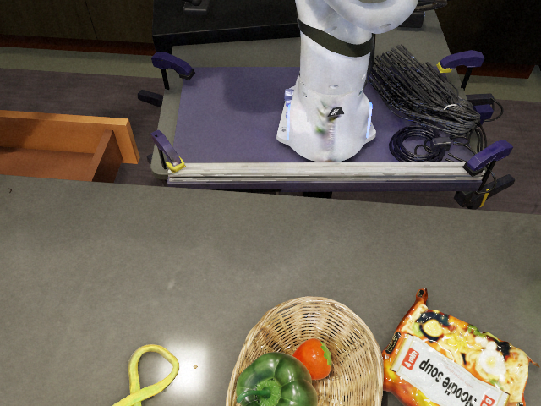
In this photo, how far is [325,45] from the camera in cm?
74.7

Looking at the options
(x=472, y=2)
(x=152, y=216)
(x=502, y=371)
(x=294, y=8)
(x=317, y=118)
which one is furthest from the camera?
(x=472, y=2)

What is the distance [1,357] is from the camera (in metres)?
0.621

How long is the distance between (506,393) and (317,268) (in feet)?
0.887

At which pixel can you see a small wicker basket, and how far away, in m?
(374, 392), 0.542 m

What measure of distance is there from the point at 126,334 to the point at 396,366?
33.3 cm

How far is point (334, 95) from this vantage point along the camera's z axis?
808 mm

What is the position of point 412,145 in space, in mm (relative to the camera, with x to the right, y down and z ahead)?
(270, -109, 961)

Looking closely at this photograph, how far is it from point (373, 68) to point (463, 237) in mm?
483

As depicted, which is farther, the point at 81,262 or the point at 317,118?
the point at 317,118

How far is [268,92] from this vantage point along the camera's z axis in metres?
1.055

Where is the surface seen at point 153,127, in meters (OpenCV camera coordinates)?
(-0.512, -0.331, 2.202)

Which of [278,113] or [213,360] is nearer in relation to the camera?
[213,360]

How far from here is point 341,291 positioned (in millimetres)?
677

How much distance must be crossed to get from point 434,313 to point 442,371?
2.71 inches

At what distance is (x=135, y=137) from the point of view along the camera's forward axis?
216.3cm

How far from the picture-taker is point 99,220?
751mm

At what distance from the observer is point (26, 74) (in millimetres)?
2432
